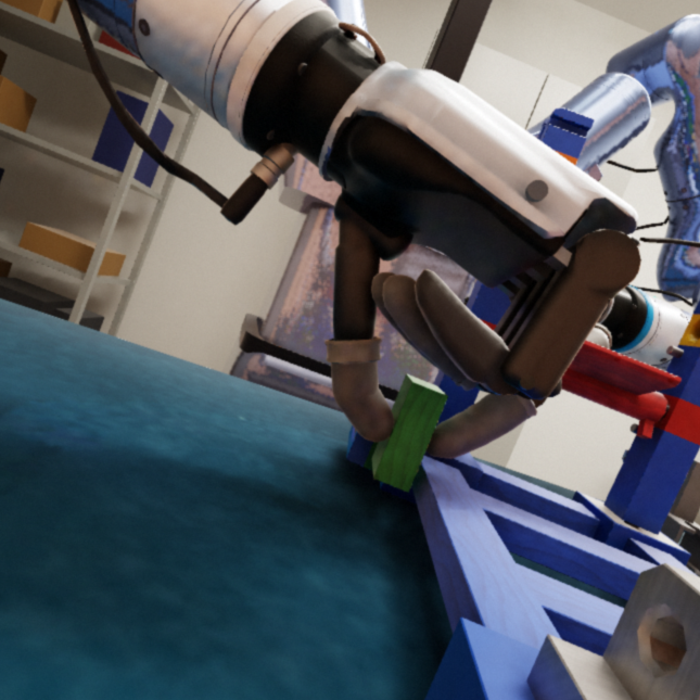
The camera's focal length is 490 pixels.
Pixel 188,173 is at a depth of 19 cm.
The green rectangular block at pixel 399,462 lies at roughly 21 cm from the camera.
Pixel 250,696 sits 10 cm from the camera.
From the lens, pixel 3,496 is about 13 cm away.
